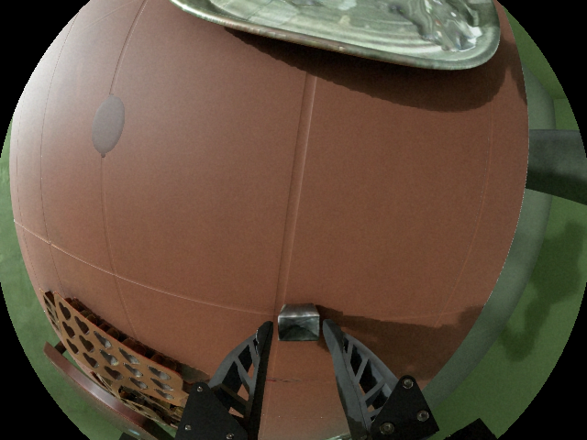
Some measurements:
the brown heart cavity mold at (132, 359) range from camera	14 cm
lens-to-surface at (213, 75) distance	9 cm
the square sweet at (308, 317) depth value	12 cm
